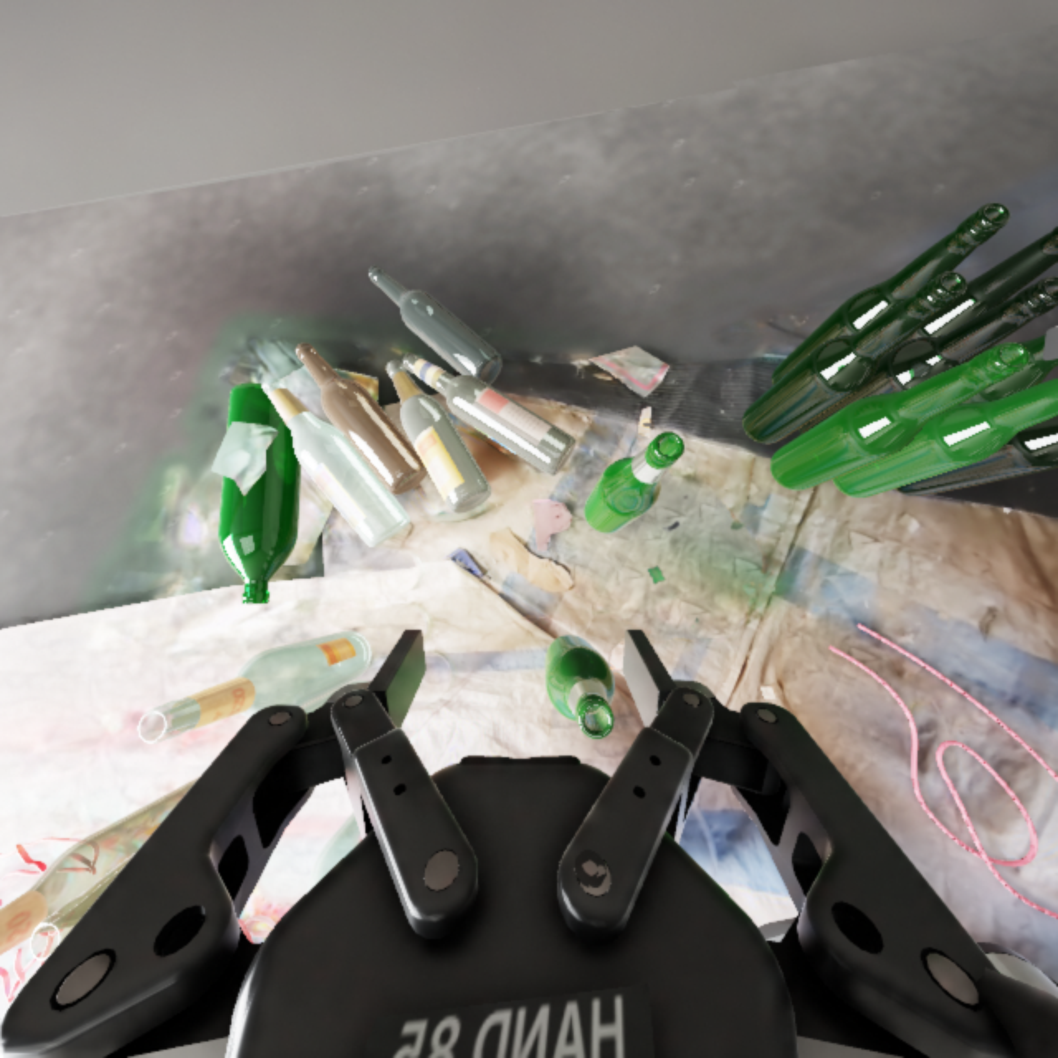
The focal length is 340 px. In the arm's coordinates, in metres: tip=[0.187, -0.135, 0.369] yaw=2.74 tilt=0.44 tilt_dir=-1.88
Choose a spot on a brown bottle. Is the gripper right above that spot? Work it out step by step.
Brown bottle: pixel (377, 447)
Spot straight below the gripper: (537, 600)
Offset right in the image ≈ -0.226 m
Offset up in the image ≈ 0.217 m
Image right, in the arm's axes = (cos(yaw), sin(yaw)) = (cos(2.74), sin(2.74)) = (-0.920, 0.391)
Image up, in the arm's axes = (-sin(yaw), cos(yaw)) = (-0.391, -0.920)
Move = offset right × image right + offset up × image up = -0.226 × (-0.920, 0.391) + 0.217 × (-0.391, -0.920) = (0.123, -0.288) m
Target = tip + move = (0.187, -0.135) + (0.123, -0.288) = (0.310, -0.423) m
Distance to move = √(0.123² + (-0.288)²) = 0.313 m
Lined up (within 0.02 m)? 0.313 ≥ 0.02, so no
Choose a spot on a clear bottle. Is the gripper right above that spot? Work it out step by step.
Clear bottle: pixel (343, 471)
Spot straight below the gripper: (537, 600)
Offset right in the image ≈ -0.261 m
Offset up in the image ≈ 0.174 m
Image right, in the arm's axes = (cos(yaw), sin(yaw)) = (cos(2.74), sin(2.74)) = (-0.920, 0.391)
Image up, in the arm's axes = (-sin(yaw), cos(yaw)) = (-0.391, -0.920)
Move = offset right × image right + offset up × image up = -0.261 × (-0.920, 0.391) + 0.174 × (-0.391, -0.920) = (0.172, -0.262) m
Target = tip + move = (0.187, -0.135) + (0.172, -0.262) = (0.359, -0.397) m
Distance to move = √(0.172² + (-0.262)²) = 0.313 m
Lined up (within 0.02 m)? 0.313 ≥ 0.02, so no
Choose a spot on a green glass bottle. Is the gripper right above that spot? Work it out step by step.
Green glass bottle: pixel (605, 503)
Spot straight below the gripper: (537, 600)
Offset right in the image ≈ 0.082 m
Offset up in the image ≈ 0.117 m
Image right, in the arm's axes = (cos(yaw), sin(yaw)) = (cos(2.74), sin(2.74)) = (-0.920, 0.391)
Image up, in the arm's axes = (-sin(yaw), cos(yaw)) = (-0.391, -0.920)
Move = offset right × image right + offset up × image up = 0.082 × (-0.920, 0.391) + 0.117 × (-0.391, -0.920) = (-0.121, -0.076) m
Target = tip + move = (0.187, -0.135) + (-0.121, -0.076) = (0.066, -0.211) m
Distance to move = √((-0.121)² + (-0.076)²) = 0.143 m
Lined up (within 0.02 m)? 0.143 ≥ 0.02, so no
